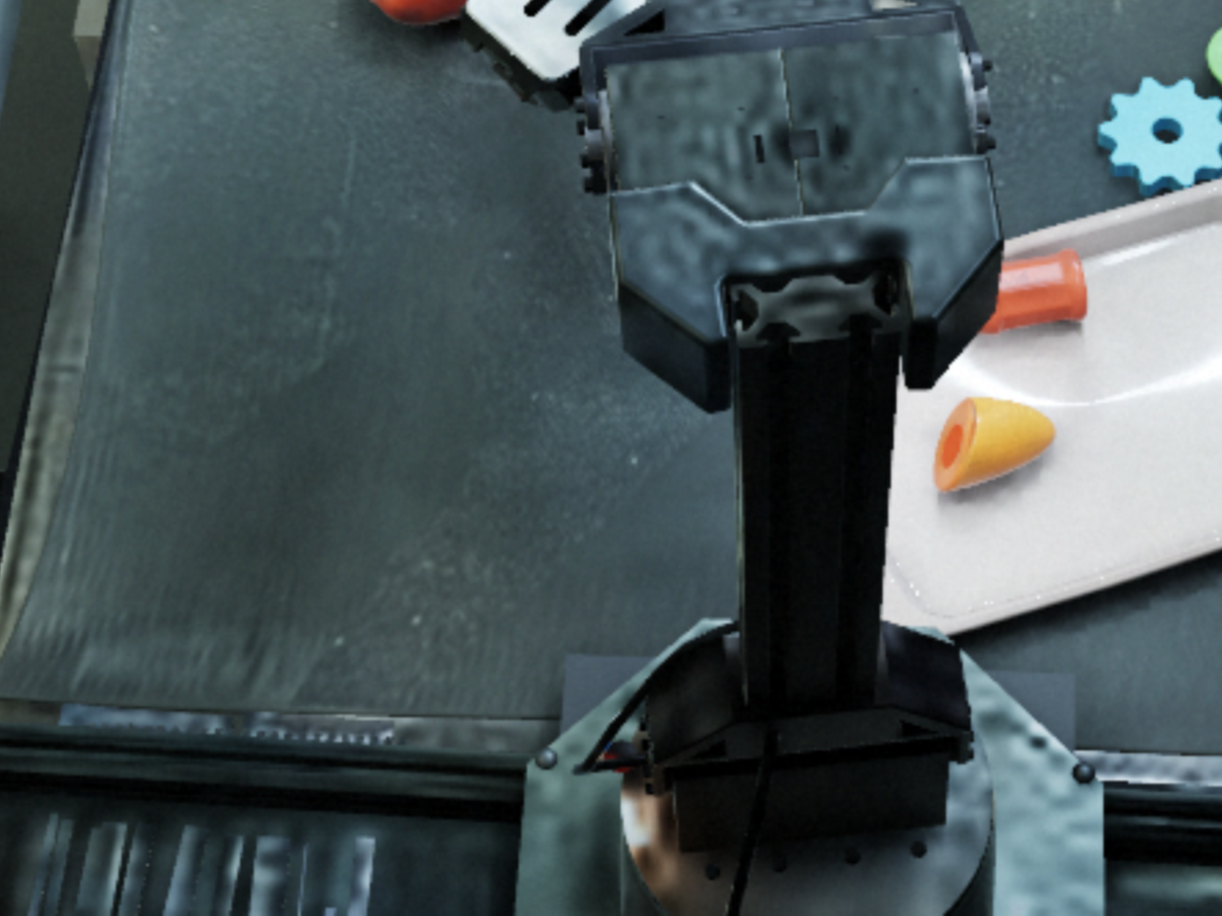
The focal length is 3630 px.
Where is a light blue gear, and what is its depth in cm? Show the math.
Location: (1206, 128)
Opposite edges: (1111, 150), (1221, 116)
Span in pixels = sqrt((1221 - 1111)^2 + (150 - 116)^2) = 115 px
True span ≈ 4.7 cm
Depth = focal length * true span / span in pixels = 3630 * 4.7 / 115 = 148.4 cm
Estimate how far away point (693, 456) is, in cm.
139.0
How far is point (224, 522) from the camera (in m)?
1.382
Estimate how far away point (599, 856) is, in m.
1.272
